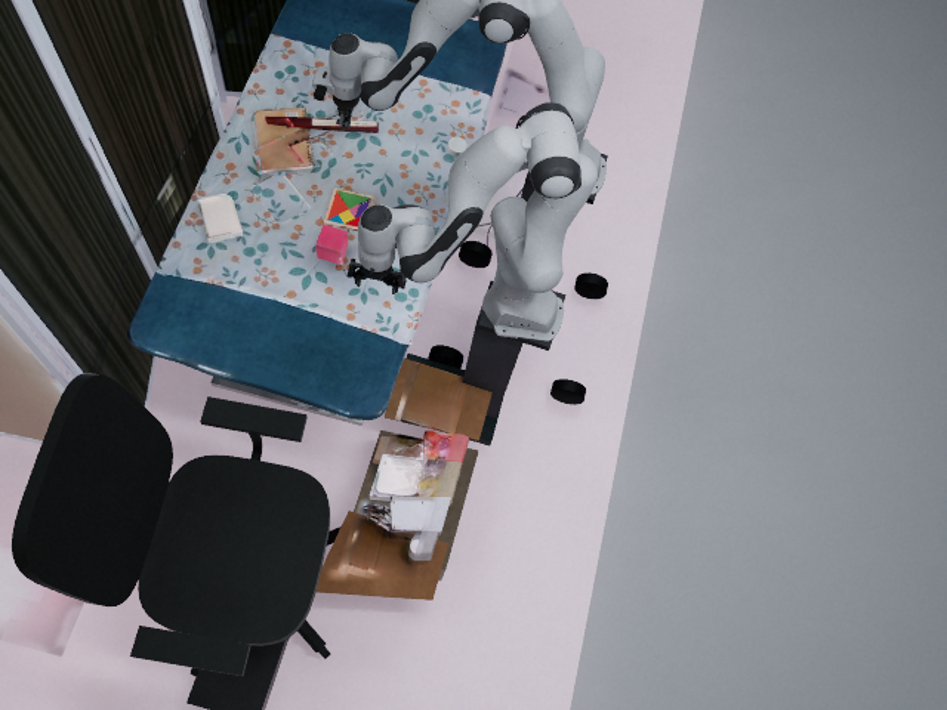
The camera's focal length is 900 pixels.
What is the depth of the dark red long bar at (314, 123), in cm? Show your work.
Actual size ≈ 33.0 cm
Edge pixels: (265, 120), (378, 127)
Size in pixels = √((378 − 265)² + (127 − 120)²) = 113 px
Distance = focal length × actual size / size in pixels = 900 × 33.0 / 113 = 262.8 cm
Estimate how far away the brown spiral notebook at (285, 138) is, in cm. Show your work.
Actual size ≈ 15.4 cm
Edge pixels: (257, 143), (310, 135)
Size in pixels = √((310 − 257)² + (143 − 135)²) = 54 px
Distance = focal length × actual size / size in pixels = 900 × 15.4 / 54 = 256.7 cm
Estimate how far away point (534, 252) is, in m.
2.080
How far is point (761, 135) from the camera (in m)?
3.739
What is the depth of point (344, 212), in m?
2.553
